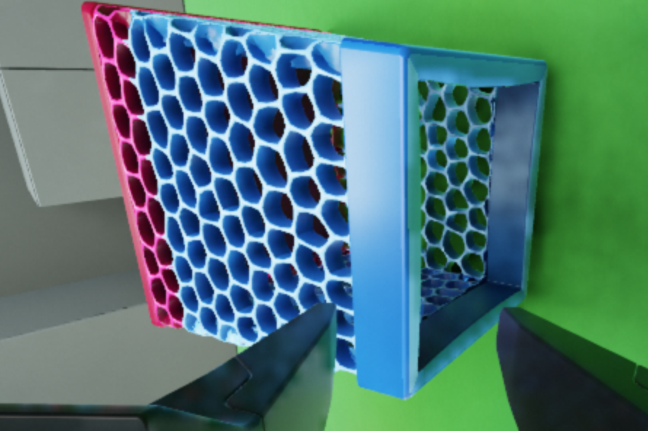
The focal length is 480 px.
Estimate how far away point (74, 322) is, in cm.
165.1
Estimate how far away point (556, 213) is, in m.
0.187
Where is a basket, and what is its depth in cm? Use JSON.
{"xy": [197, 176], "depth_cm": 17.2}
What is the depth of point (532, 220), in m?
0.193
